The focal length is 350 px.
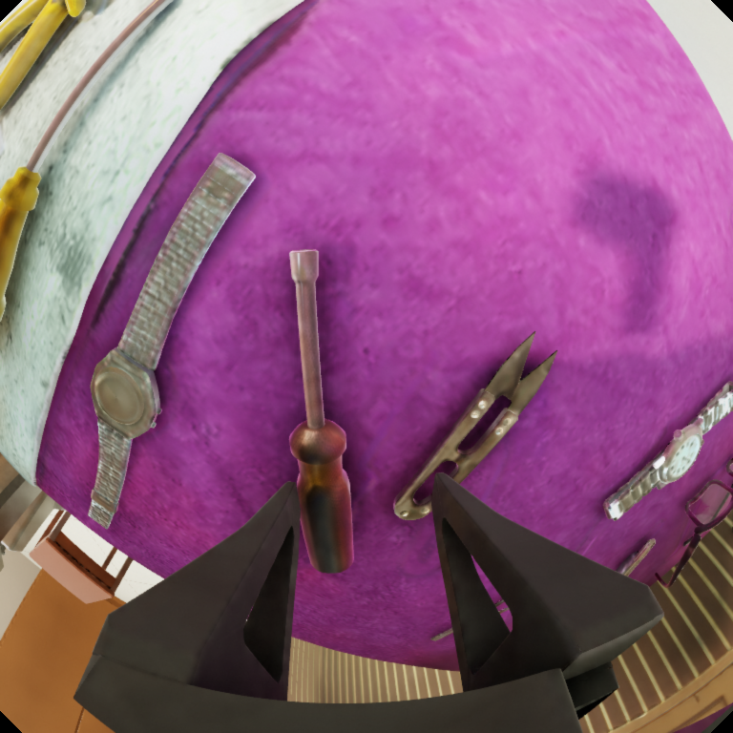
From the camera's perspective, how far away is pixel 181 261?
0.326ft

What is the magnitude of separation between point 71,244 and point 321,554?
6.18 inches

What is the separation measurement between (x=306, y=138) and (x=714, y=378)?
25.3cm

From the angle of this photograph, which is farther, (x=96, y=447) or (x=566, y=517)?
(x=566, y=517)

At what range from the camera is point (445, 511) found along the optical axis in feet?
0.30

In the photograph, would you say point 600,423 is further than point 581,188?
Yes

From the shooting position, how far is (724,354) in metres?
0.13

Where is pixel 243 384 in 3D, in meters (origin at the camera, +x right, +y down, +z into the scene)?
(-0.045, 0.007, 0.122)

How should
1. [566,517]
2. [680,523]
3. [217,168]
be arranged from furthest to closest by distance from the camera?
[680,523], [566,517], [217,168]

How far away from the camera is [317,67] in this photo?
81mm

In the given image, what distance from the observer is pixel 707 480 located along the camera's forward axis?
177 millimetres

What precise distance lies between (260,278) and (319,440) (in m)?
0.06

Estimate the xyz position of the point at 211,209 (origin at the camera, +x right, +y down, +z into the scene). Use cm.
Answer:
(-4.9, -4.9, 9.4)

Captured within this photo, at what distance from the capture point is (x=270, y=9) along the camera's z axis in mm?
66

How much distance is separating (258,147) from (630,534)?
31.8 centimetres

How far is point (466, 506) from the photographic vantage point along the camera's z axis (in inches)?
3.08

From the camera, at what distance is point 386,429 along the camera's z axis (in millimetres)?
134
